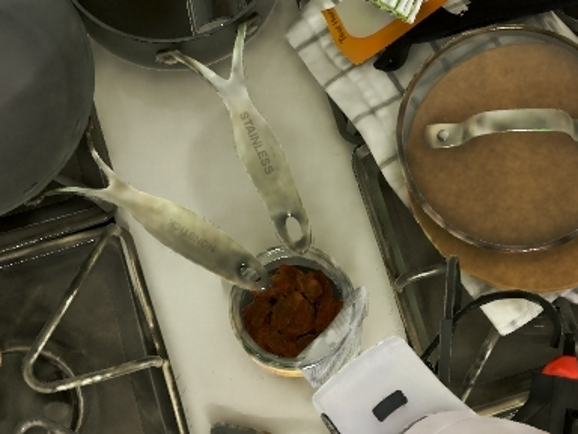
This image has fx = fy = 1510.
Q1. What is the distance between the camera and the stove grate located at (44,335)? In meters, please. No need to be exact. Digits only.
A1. 1.05

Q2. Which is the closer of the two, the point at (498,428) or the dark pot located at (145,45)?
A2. point at (498,428)

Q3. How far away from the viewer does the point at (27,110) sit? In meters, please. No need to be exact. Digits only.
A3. 1.08

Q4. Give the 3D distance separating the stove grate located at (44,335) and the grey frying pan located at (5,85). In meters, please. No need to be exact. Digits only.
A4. 0.18

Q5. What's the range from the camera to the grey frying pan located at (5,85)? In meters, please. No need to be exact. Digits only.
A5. 1.08

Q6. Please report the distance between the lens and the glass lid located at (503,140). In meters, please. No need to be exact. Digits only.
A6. 1.04

